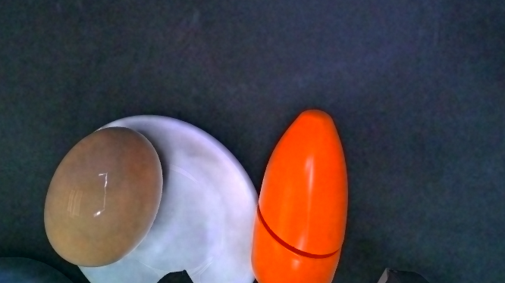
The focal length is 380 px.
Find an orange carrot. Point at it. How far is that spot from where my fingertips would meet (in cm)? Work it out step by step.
Where the fingertips would meet: pixel (289, 276), depth: about 11.1 cm
Orange carrot: pixel (296, 225), depth: about 13.2 cm
Forward = object depth - fingertip depth = 13.2 - 11.1 = 2.1 cm
Right of the fingertips: about 0.3 cm
Down from the fingertips: about -0.7 cm
Distance = sqrt(forward^2 + right^2 + down^2) = sqrt(2.1^2 + 0.3^2 + (-0.7)^2) = 2.2 cm
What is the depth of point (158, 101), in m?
0.173
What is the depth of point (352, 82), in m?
0.154
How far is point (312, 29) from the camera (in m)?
0.154
